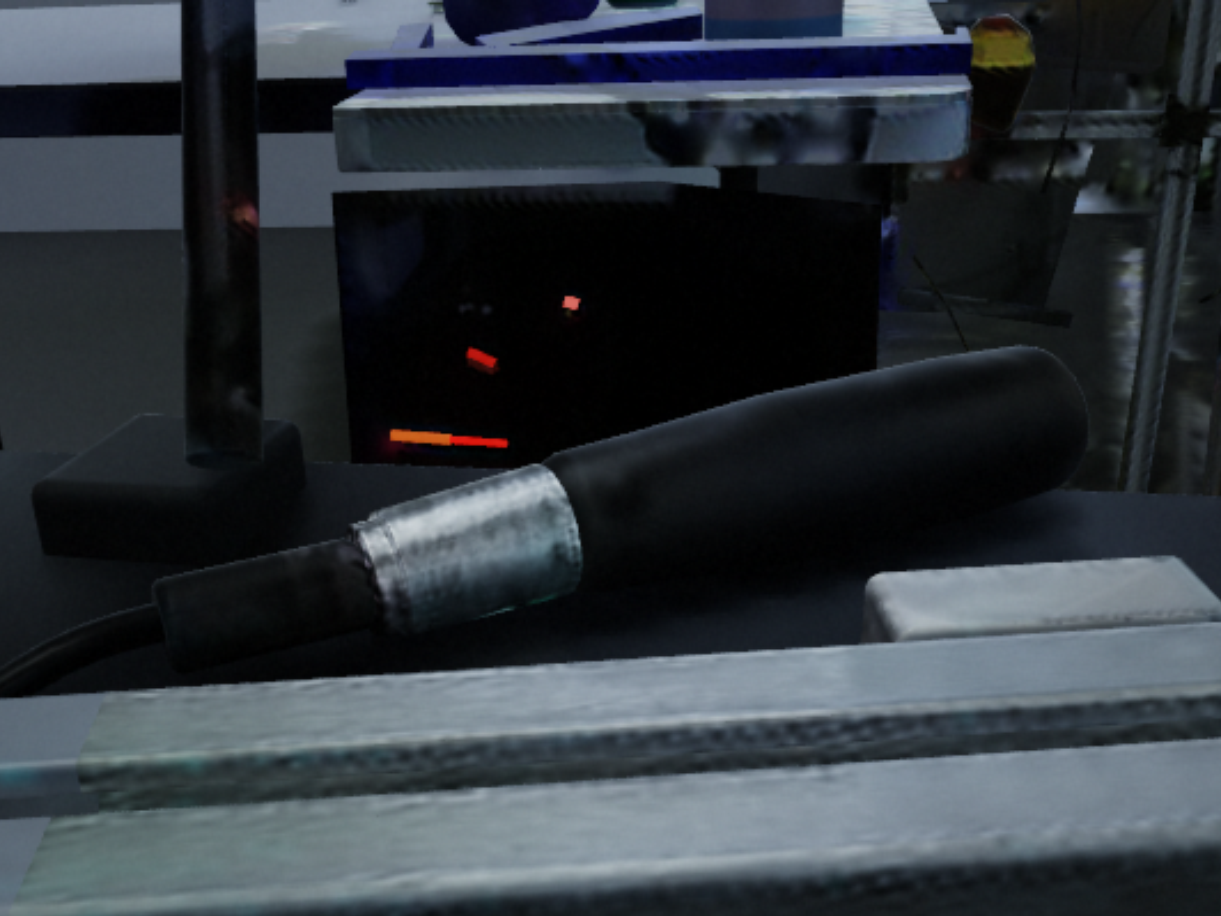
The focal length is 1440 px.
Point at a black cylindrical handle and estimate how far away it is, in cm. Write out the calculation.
Pixel: (935, 414)
Edges: (160, 616), (1087, 410)
Size in pixels = √((1087 - 160)² + (616 - 410)²) = 950 px
Physical size ≈ 19.0 cm
Distance from the camera = focal length × physical size / size in pixels = 1440 × 19.0 / 950 = 28.8 cm
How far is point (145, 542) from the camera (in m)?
0.311
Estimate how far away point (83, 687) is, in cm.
26.5
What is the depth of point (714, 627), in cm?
27.6
